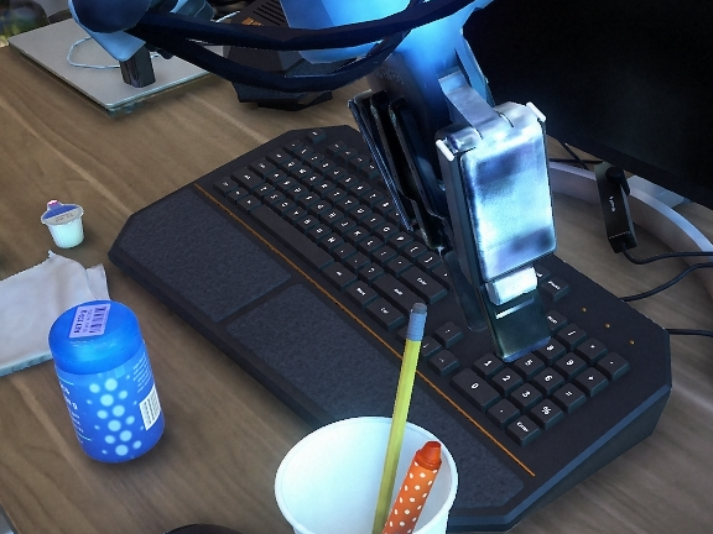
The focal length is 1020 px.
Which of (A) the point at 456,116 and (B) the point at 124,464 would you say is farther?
(B) the point at 124,464

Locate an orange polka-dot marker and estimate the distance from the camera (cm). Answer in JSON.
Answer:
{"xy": [402, 524], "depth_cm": 51.2}

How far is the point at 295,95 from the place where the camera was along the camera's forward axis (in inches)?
42.44

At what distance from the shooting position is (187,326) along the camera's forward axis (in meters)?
0.799

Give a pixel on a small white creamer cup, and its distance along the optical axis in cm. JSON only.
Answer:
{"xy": [58, 219], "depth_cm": 90.3}

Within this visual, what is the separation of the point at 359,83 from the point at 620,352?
60.0 centimetres

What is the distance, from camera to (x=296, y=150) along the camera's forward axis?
92.8 centimetres

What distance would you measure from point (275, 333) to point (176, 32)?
1.651 feet

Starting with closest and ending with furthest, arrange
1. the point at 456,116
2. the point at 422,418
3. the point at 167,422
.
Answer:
the point at 456,116 → the point at 422,418 → the point at 167,422

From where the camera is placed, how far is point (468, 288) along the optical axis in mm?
407

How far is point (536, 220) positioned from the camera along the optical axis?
1.084 feet

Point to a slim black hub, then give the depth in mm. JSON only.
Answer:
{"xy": [612, 177], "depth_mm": 841}

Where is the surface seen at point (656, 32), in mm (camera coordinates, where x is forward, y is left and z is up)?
(681, -201, 157)

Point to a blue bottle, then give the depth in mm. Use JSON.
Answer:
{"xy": [116, 364], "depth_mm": 632}

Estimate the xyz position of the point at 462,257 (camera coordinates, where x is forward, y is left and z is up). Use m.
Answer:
(0.341, -0.035, 0.003)

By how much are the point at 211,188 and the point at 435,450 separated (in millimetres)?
475

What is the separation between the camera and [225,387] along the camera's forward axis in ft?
2.403

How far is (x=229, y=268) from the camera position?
2.651ft

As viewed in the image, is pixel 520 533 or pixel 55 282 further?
pixel 55 282

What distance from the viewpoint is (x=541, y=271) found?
72.3 cm

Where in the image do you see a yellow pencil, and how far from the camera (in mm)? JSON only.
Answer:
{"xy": [416, 318], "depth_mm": 497}

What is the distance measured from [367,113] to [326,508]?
23.6cm
